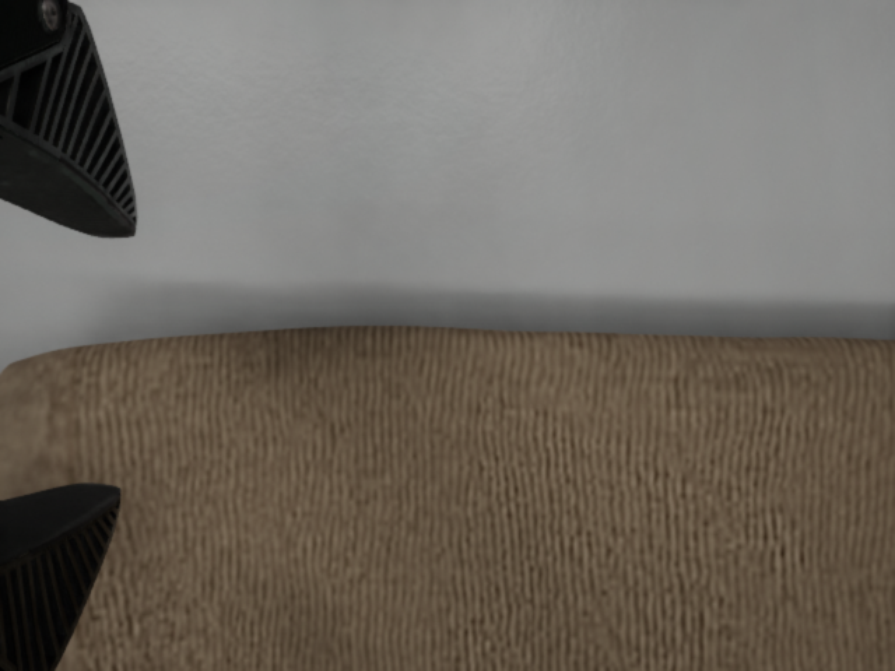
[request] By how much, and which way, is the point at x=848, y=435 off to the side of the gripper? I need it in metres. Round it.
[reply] right by 0.16 metres
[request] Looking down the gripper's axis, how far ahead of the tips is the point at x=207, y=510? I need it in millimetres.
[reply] 30 millimetres
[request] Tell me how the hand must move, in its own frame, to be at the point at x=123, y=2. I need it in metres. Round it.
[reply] left by 0.02 metres, up by 0.10 metres, forward by 0.05 metres
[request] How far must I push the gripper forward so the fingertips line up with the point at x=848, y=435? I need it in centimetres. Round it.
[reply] 3 centimetres
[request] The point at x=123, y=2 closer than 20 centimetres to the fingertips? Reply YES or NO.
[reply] YES
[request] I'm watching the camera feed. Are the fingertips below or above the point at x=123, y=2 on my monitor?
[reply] below
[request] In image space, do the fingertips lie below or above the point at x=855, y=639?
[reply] above
